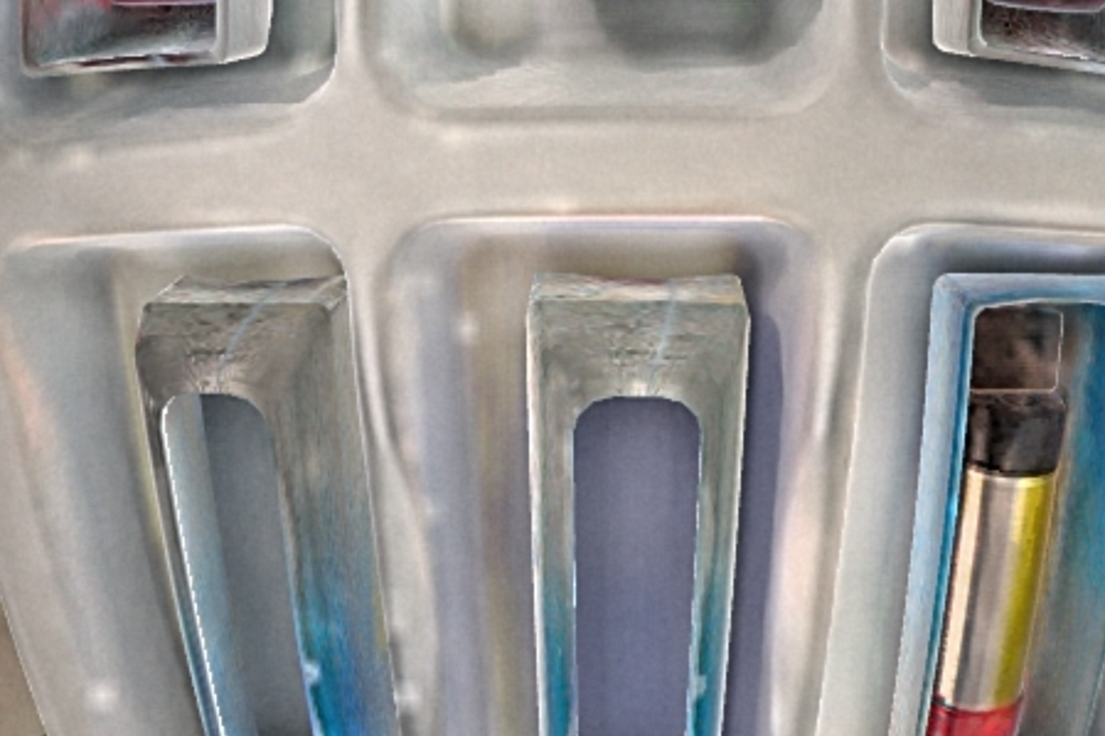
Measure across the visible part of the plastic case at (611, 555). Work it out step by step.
Physical size: about 2.4 cm
Endpoints: (532, 555), (735, 555)
Apparent size = 735 - 532 = 203 px
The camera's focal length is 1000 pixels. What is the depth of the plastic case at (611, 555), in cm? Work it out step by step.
Distance = focal length * physical size / apparent size = 1000 * 2.4 / 203 = 11.8 cm
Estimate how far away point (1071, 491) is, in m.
0.127
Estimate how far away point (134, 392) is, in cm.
12.9
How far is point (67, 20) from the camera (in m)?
0.097
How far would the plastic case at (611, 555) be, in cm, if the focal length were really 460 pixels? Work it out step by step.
Distance = focal length * physical size / apparent size = 460 * 2.4 / 203 = 5.4 cm
